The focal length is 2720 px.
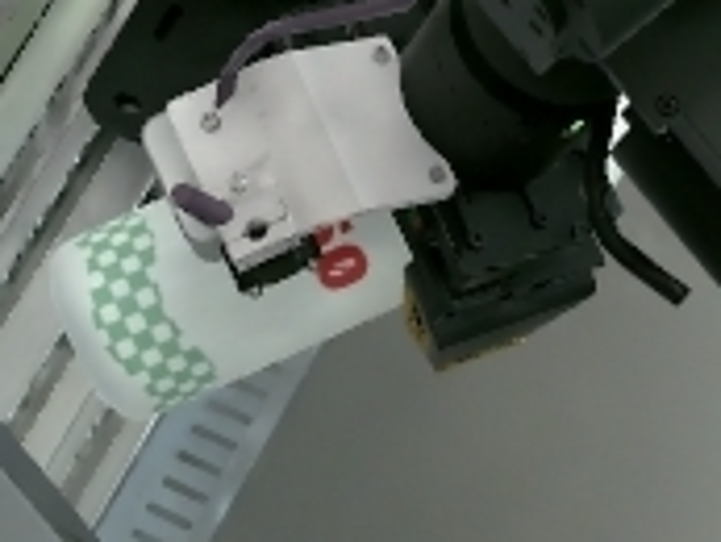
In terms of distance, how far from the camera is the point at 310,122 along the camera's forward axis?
0.79m

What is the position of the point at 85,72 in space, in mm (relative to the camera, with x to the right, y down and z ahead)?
(-107, -77, 1086)

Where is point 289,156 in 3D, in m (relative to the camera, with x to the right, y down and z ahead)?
(-0.020, -0.033, 0.785)

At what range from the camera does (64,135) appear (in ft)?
3.43

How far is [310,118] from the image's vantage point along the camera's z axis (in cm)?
78.7

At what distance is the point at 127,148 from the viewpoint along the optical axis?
1040mm

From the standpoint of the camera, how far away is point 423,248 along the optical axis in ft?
2.65

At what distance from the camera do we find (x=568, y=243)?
2.638 ft

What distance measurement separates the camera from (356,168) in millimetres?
784

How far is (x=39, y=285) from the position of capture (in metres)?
1.02

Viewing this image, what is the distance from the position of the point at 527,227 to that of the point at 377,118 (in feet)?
0.18

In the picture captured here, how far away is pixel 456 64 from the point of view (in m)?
0.77

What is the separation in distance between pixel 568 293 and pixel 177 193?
0.15 meters

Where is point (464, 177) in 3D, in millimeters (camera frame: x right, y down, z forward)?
(31, -28, 800)
